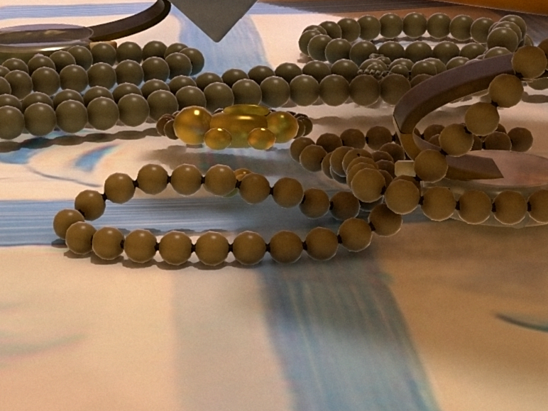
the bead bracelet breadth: 1 cm
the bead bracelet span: 4 cm
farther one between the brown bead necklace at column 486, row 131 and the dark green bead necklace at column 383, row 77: the dark green bead necklace
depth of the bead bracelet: 30 cm
